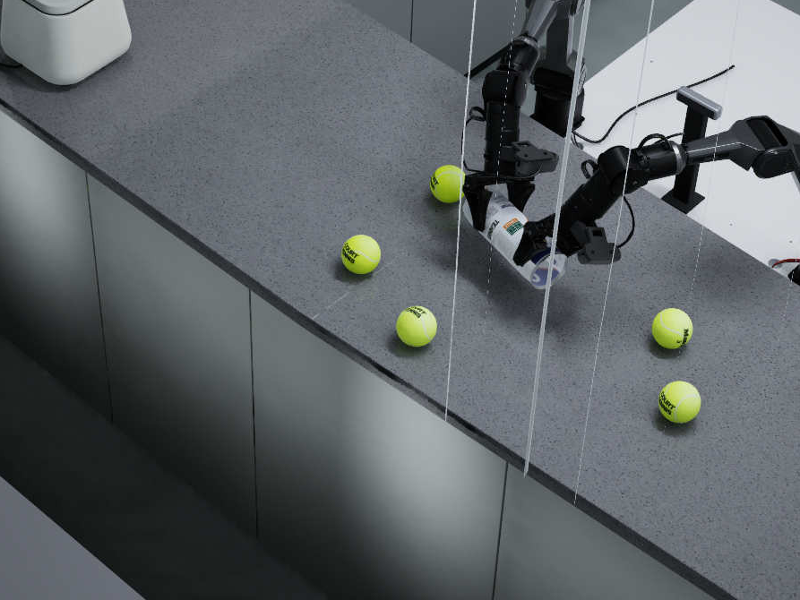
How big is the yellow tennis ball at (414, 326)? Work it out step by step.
True span ~ 6.8 cm
Endpoints: (395, 326), (436, 326)
Span in pixels = 436 - 395 = 41 px
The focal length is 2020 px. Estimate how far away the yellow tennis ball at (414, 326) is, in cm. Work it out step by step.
Distance = focal length * true span / span in pixels = 2020 * 6.8 / 41 = 335.0 cm
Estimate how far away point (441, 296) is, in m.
3.442
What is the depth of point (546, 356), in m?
3.350
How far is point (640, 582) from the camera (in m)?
3.193
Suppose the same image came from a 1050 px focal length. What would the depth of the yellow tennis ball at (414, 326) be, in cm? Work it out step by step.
Distance = focal length * true span / span in pixels = 1050 * 6.8 / 41 = 174.1 cm
